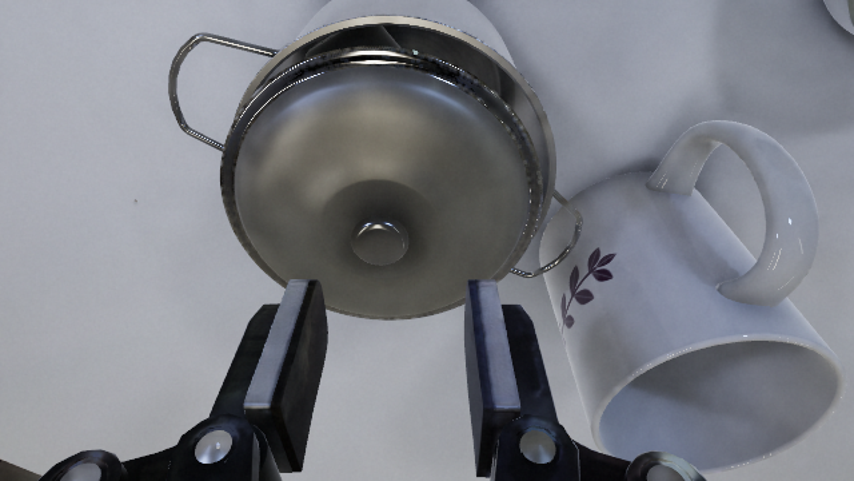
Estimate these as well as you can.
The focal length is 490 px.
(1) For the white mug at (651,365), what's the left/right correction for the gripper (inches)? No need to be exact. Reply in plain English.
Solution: The left-right offset of the white mug with respect to the end effector is 3 inches to the right.
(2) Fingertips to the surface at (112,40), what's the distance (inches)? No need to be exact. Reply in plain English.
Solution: The surface at (112,40) is located 6 inches from the end effector's fingertips.
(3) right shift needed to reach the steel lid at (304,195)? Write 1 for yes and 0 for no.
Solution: 0
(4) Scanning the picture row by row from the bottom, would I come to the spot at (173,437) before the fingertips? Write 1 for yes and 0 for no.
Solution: 1.
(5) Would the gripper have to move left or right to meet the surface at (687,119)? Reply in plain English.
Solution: The lateral correction needed for the surface at (687,119) is to the right.
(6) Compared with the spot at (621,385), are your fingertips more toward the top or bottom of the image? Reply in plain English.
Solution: The fingertips are nearer the top of the image than the spot at (621,385).
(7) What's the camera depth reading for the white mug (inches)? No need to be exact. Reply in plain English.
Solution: The camera sees the white mug at a depth of 6 inches.
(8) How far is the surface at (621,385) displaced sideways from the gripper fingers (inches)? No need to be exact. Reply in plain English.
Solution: Lining my fingers up with the surface at (621,385) takes a sideways move of 3 inches to the right.
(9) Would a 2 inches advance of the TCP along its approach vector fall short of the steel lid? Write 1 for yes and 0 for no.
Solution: 0
